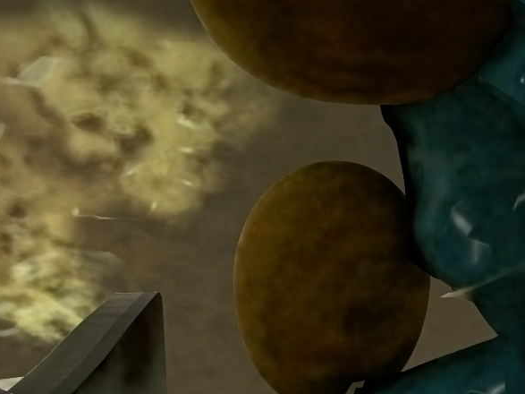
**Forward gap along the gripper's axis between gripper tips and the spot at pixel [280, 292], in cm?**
Roughly 1.5 centimetres.

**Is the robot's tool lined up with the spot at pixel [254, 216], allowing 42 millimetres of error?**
Yes

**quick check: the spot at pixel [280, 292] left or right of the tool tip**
Left!

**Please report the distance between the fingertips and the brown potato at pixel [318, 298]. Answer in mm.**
Approximately 14 millimetres.

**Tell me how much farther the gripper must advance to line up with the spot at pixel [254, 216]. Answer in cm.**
2.3 centimetres ahead.

